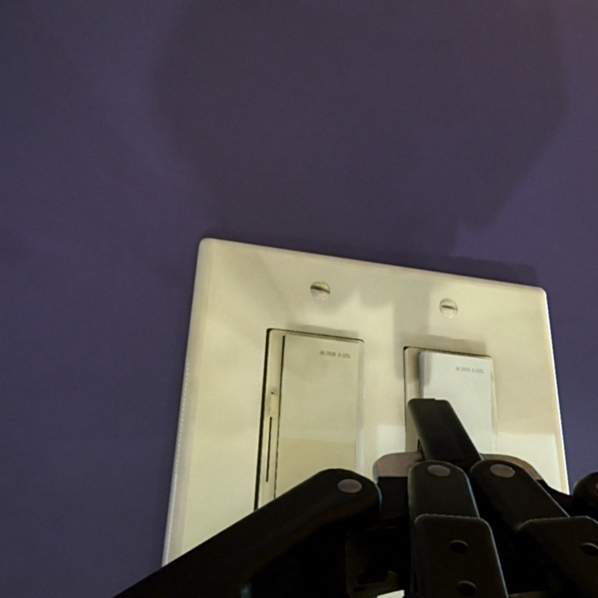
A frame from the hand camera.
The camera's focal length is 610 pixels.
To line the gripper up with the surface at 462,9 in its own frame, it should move 4 centimeters to the right and 14 centimeters up.
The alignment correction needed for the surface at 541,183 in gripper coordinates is 6 centimeters to the right and 6 centimeters up.
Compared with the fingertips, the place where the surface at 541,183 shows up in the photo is higher.
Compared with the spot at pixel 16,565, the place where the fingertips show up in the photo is higher.
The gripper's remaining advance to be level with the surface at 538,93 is 13 centimeters.
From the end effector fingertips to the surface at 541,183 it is 14 centimeters.
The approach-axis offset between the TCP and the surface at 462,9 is 15 centimeters.
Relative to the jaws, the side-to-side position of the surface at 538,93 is 7 centimeters to the right.
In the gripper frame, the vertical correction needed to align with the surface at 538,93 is 10 centimeters up.
